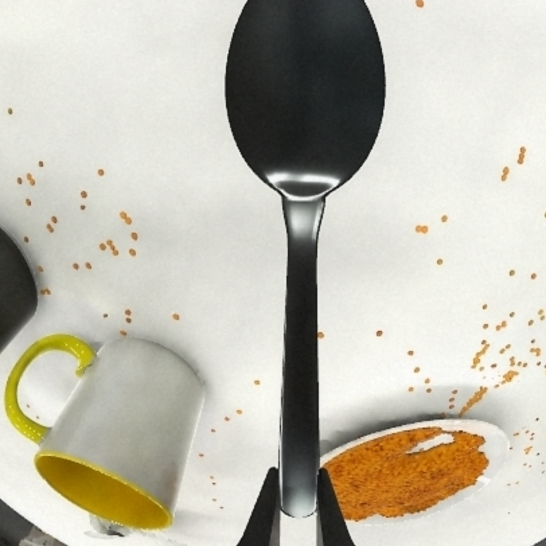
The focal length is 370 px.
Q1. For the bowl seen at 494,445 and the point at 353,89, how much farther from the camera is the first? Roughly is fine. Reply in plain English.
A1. The bowl seen at 494,445 sits 0.18 m further back.

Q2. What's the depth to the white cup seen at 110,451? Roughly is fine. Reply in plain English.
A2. Depth: 0.15 m.

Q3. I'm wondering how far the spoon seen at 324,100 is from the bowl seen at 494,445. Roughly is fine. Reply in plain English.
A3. Approximately 0.31 m.

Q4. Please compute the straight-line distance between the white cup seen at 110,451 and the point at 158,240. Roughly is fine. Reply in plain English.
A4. They're about 0.11 m apart.

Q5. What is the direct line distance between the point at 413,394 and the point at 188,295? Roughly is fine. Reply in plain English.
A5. Approximately 0.17 m.

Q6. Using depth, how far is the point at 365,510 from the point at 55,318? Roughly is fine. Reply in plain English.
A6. My estimate is 0.32 m.

